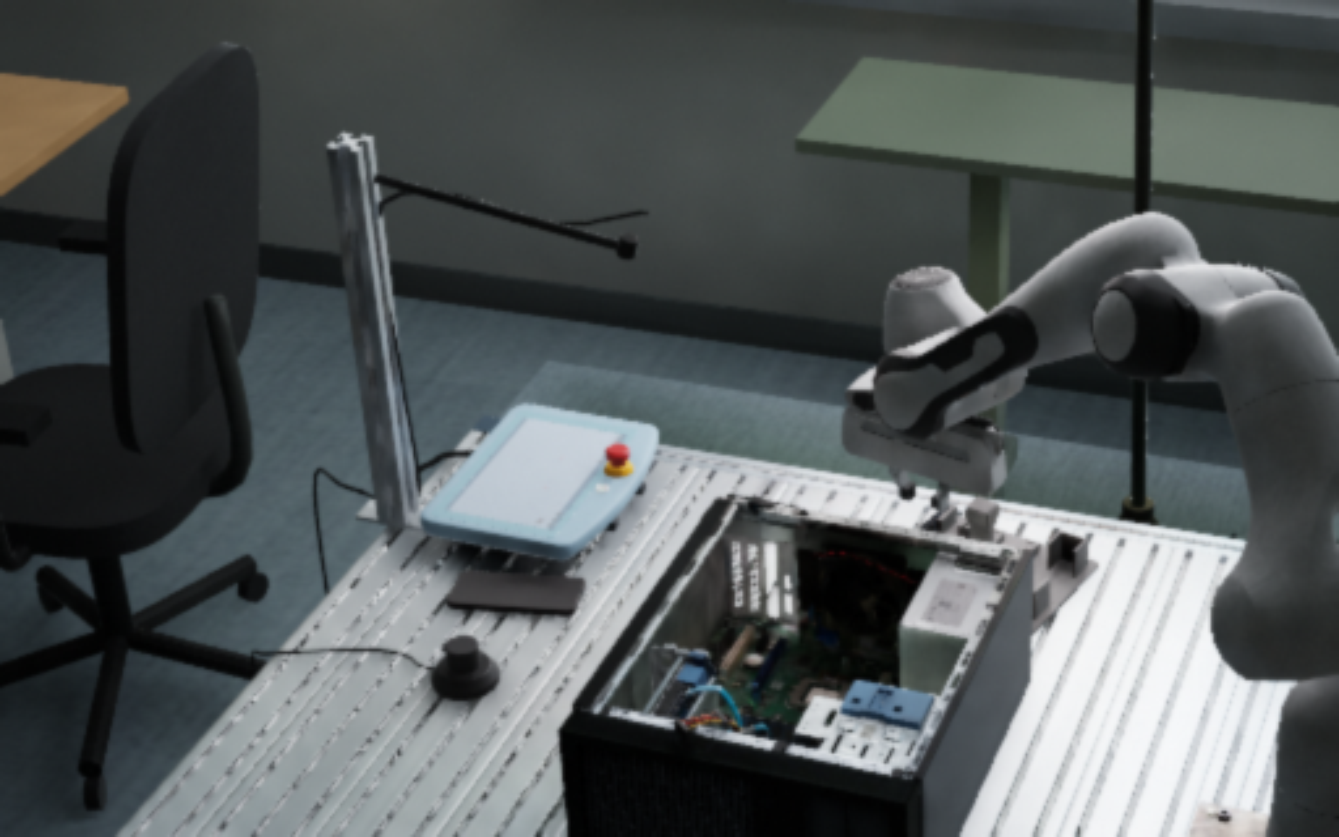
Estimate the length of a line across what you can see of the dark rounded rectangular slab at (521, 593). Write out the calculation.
Actual size ≈ 15.3 cm
Edge pixels: (452, 589), (580, 597)
Size in the image = √((580 − 452)² + (597 − 589)²) = 128 px
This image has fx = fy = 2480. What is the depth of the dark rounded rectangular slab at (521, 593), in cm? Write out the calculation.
Distance = focal length × actual size ÷ size in the image = 2480 × 15.3 ÷ 128 = 296.4 cm
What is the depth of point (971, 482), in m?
2.81
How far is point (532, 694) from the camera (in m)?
2.75
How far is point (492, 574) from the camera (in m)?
2.94
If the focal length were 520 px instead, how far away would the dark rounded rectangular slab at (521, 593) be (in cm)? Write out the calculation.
Distance = focal length × actual size ÷ size in the image = 520 × 15.3 ÷ 128 = 62.2 cm
